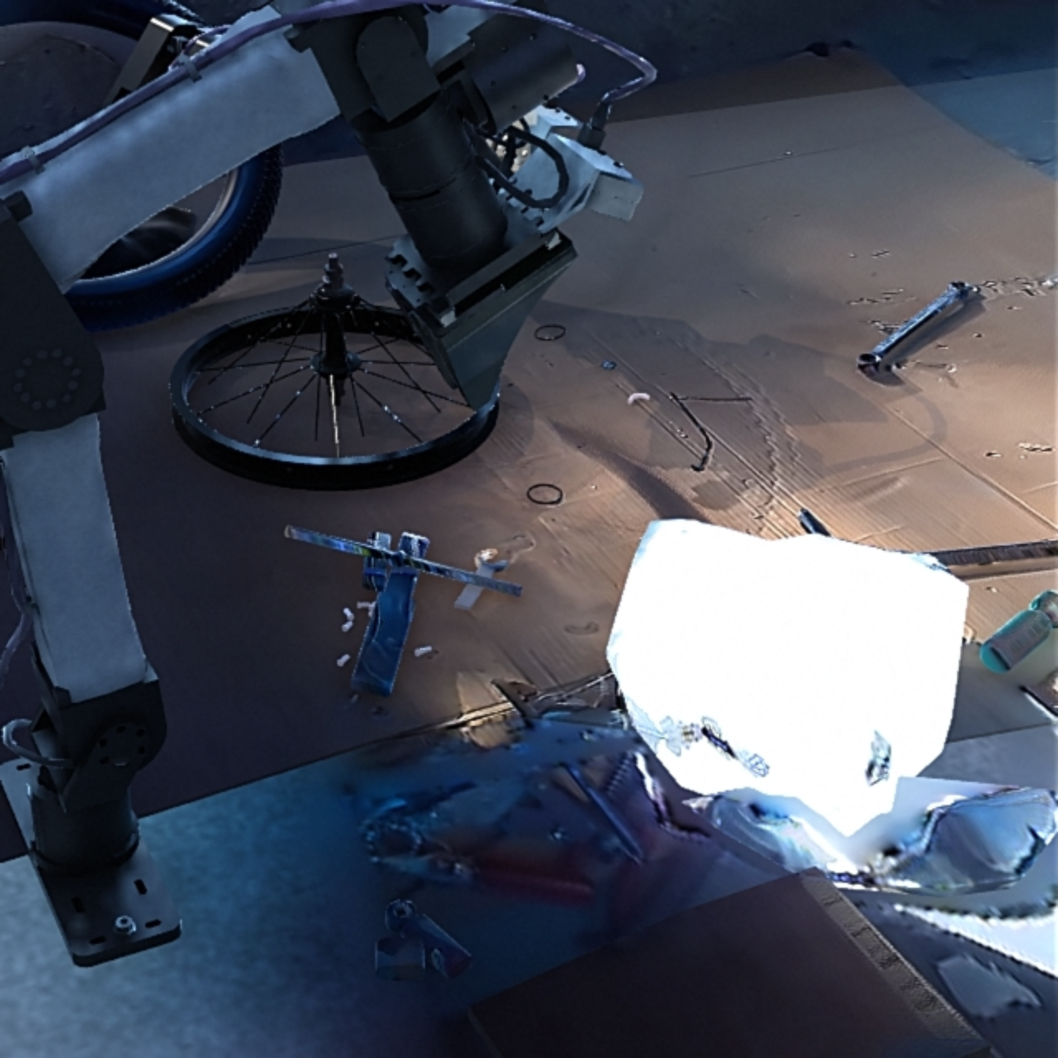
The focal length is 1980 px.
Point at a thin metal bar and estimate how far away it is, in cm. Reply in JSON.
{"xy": [402, 559], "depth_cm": 155.4}
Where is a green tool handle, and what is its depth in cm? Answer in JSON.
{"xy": [1030, 630], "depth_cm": 149.6}
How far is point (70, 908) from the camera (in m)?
1.241
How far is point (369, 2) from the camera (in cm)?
103.4
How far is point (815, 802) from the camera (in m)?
1.321
